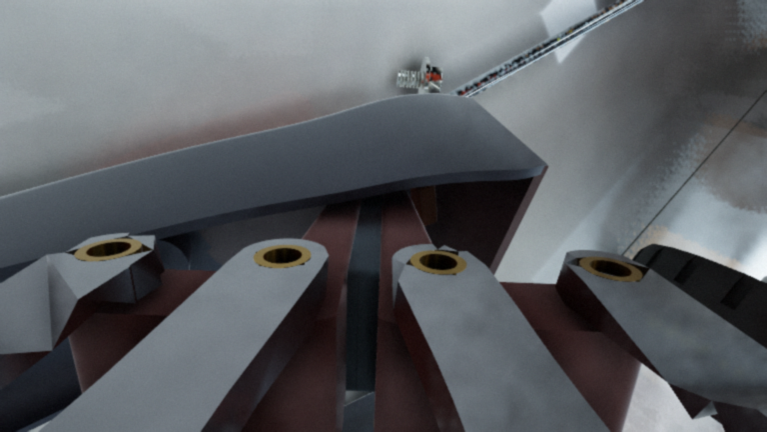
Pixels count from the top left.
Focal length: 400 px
The silver screw located at (426, 76) sits 54 mm from the gripper's fingertips.
In the plane perpendicular to the gripper's axis, the tool must move to align with pixel (183, 81) by 53 mm to the left and 33 mm up.
Weighing pixel (594, 34) against pixel (112, 133), the one closer to the hand is pixel (112, 133).
The approach depth from the fingertips to pixel (183, 81) is about 13 mm.
